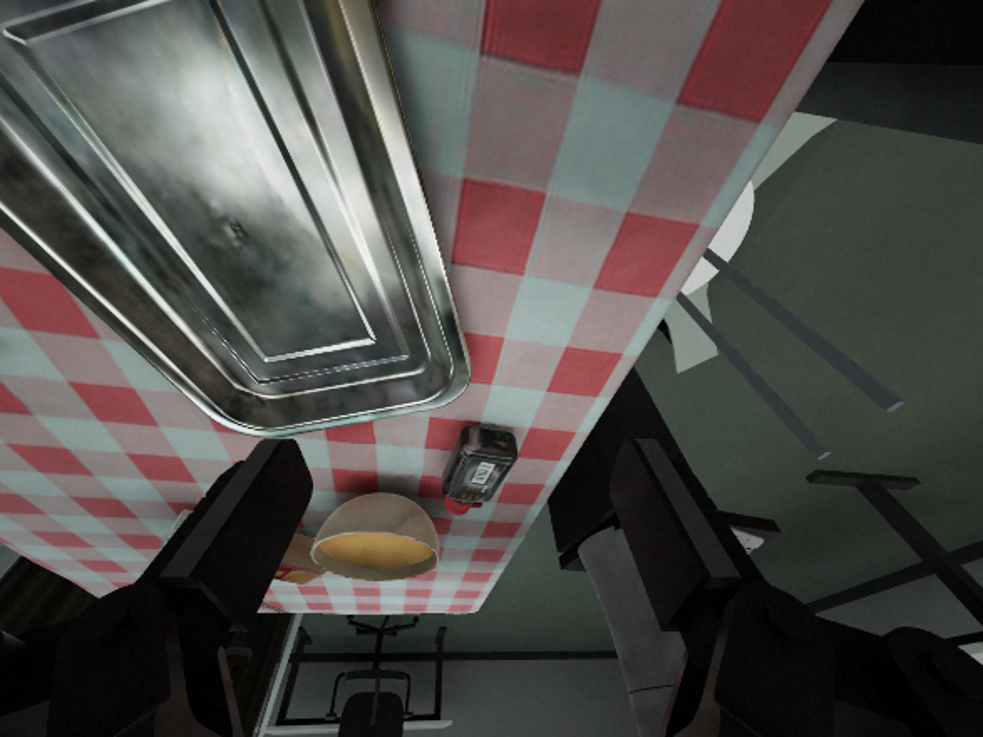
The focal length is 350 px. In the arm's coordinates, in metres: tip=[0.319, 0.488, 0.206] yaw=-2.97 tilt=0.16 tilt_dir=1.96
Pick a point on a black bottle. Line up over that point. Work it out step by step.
Black bottle: pixel (489, 463)
Where the gripper would land: (460, 265)
Offset right in the image ≈ 0.017 m
Offset up in the image ≈ -0.141 m
Image right, in the arm's axes = (cos(yaw), sin(yaw)) = (cos(-2.97), sin(-2.97)) = (-0.985, -0.171)
Image up, in the arm's axes = (-sin(yaw), cos(yaw)) = (0.171, -0.985)
Move = offset right × image right + offset up × image up = 0.017 × (-0.985, -0.171) + (-0.141) × (0.171, -0.985) = (-0.041, 0.136) m
Goal = tip + move = (0.319, 0.488) + (-0.041, 0.136) = (0.278, 0.624) m
Distance to move = √((-0.041)² + 0.136²) = 0.142 m
Lined up already (within 0.02 m)? 0.142 ≥ 0.02, so no
